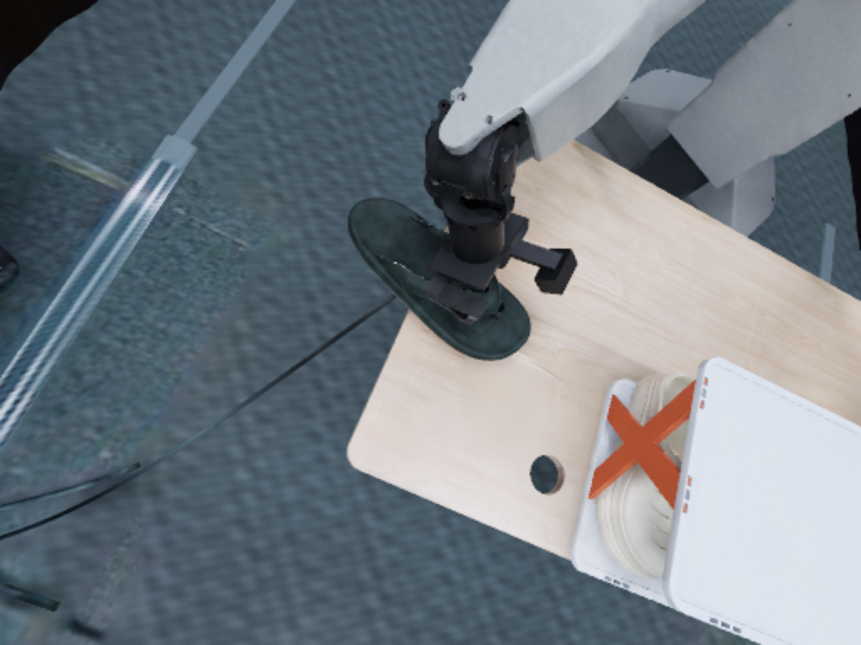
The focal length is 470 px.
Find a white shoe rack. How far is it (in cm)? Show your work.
Location: (740, 538)
Opposite edges: (708, 622), (767, 379)
Span in the image = sqrt((767 - 708)^2 + (622 - 379)^2) = 250 px
Actual span: about 25.7 cm
Depth = focal length * actual span / span in the image = 470 * 25.7 / 250 = 48.3 cm
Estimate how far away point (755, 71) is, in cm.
76.7
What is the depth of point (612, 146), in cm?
124.3
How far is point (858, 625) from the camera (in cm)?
47.5
